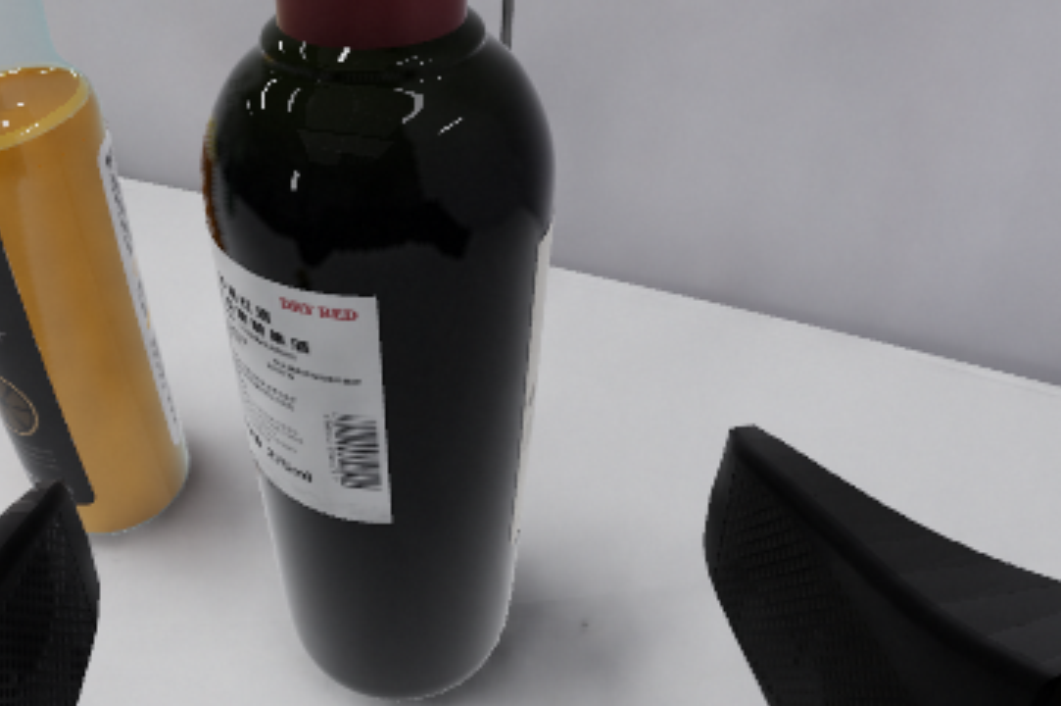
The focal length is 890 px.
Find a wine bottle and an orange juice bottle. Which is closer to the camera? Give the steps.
Wine bottle: at (351, 289), depth ≈ 13.1 cm
Orange juice bottle: at (1, 207), depth ≈ 18.8 cm
Compare the depths: 13.1 < 18.8
Answer: wine bottle
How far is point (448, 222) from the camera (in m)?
0.127
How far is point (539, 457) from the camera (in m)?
0.287
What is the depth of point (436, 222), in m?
0.127
